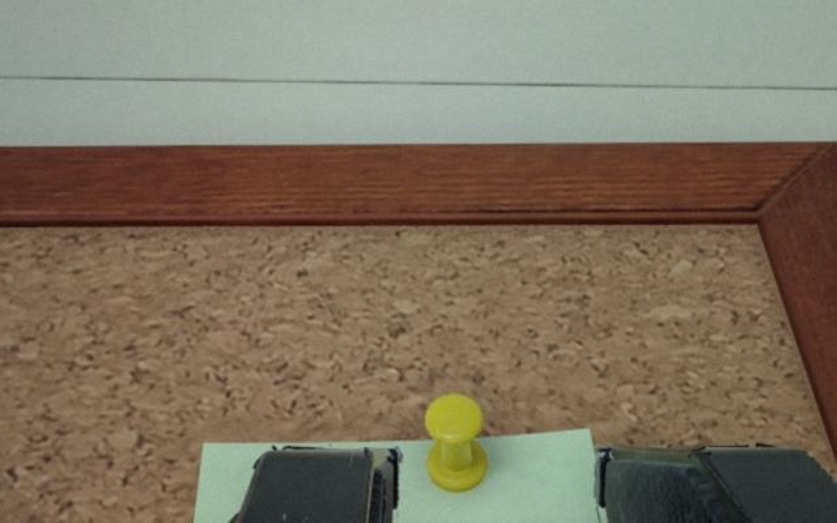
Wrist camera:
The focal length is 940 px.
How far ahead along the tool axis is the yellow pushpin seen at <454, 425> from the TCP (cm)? Estimated 2 centimetres.
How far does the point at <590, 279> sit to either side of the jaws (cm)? Best guess: 2 centimetres to the right.
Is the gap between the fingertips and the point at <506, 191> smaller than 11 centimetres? Yes
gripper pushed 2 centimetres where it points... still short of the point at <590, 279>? Yes
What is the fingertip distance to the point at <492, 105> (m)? 0.12 metres away.
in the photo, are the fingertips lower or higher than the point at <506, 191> In the photo, the fingertips appear lower than the point at <506, 191>.
